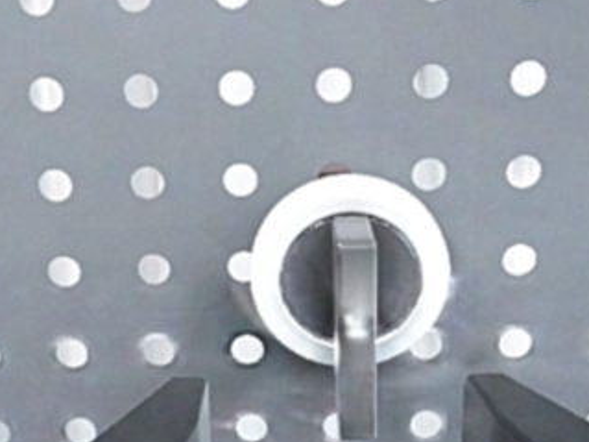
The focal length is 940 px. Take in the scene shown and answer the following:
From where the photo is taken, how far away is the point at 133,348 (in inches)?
6.73

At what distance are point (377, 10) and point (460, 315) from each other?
0.06m

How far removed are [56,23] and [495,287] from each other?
0.09 metres

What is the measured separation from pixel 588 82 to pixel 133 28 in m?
0.07

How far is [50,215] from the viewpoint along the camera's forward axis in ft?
0.53

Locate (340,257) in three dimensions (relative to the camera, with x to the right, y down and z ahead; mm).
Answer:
(7, 6, 145)

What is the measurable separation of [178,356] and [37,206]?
3.7 cm

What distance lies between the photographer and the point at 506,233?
16.5 cm

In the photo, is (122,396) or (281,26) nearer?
(281,26)

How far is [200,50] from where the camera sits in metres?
0.15

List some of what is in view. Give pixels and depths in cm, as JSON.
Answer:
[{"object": "rotary switch", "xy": [322, 270], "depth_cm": 16.0}]

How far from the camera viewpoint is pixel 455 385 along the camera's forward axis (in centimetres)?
17.4

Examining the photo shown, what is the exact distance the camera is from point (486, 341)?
172 mm

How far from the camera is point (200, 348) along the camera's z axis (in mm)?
171

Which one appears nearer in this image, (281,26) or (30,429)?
(281,26)

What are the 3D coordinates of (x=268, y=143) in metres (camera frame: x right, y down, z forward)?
(-0.004, -0.013, 0.159)

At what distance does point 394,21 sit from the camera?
0.499ft
